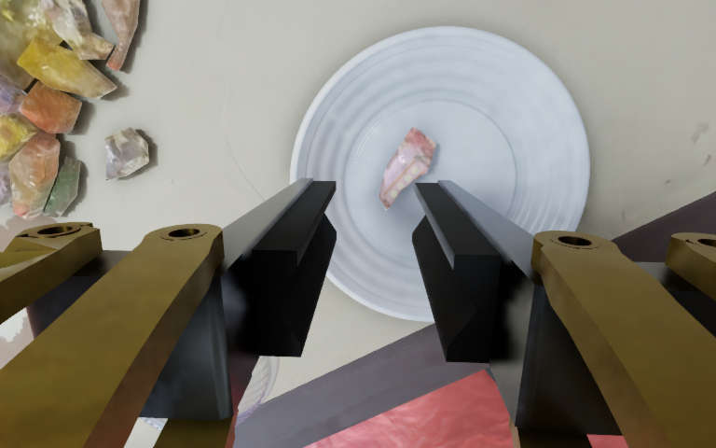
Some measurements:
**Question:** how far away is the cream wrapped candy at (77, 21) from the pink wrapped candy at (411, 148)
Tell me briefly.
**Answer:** The pink wrapped candy at (411, 148) and the cream wrapped candy at (77, 21) are 15 centimeters apart.

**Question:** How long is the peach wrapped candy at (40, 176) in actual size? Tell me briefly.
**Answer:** Measured end to end, the peach wrapped candy at (40, 176) is approximately 4 centimeters.

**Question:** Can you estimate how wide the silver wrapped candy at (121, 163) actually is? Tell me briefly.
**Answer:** To fit around the silver wrapped candy at (121, 163), the fingers should spread 2 centimeters.

